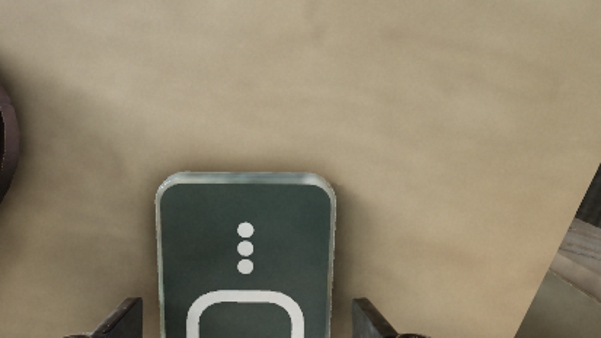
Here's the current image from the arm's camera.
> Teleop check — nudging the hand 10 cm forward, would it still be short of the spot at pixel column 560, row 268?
Yes.
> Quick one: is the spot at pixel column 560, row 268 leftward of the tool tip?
No.
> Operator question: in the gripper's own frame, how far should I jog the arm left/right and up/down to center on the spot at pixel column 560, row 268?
34.1 cm to the right and 4.6 cm down.
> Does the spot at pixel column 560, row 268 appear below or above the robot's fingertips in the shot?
Above.
